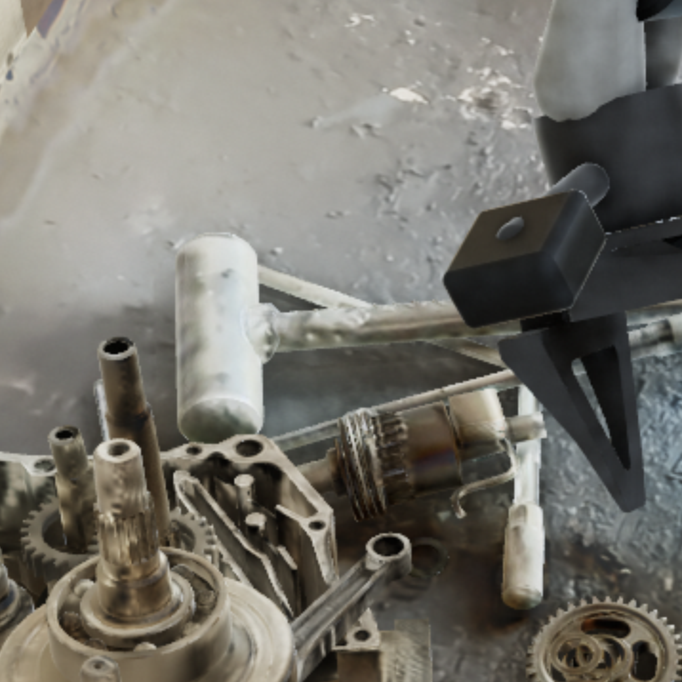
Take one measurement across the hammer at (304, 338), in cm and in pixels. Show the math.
True size: about 12.8 cm
Edge pixels: (175, 338), (456, 338)
Size in the image = 456 - 175 = 281 px
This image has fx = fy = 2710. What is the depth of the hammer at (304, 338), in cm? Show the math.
Depth = focal length * true size / size in the image = 2710 * 12.8 / 281 = 123.4 cm
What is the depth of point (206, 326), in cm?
122.6
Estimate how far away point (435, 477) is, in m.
1.183
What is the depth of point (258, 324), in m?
1.232
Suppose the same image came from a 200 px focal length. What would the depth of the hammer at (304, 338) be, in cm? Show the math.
Depth = focal length * true size / size in the image = 200 * 12.8 / 281 = 9.1 cm
